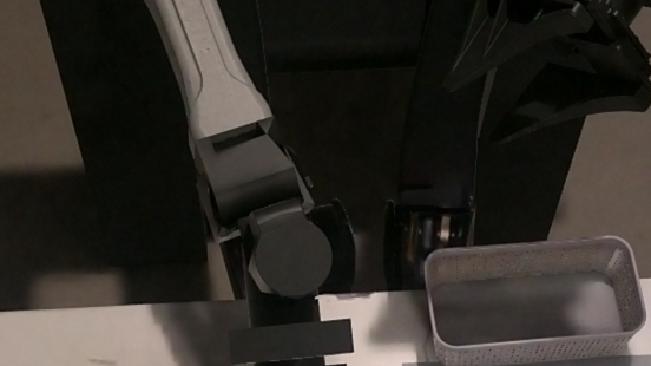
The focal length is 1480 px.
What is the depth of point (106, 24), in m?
1.615
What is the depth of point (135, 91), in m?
1.738
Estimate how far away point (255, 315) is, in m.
1.152
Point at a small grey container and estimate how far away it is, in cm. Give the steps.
Position in the image: (500, 289)
Edges: (429, 310), (642, 293)
Size in the image = sqrt((642 - 429)^2 + (310 - 293)^2) = 214 px
Actual size: about 18.6 cm
Depth = focal length * actual size / size in the image = 1480 * 18.6 / 214 = 128.6 cm
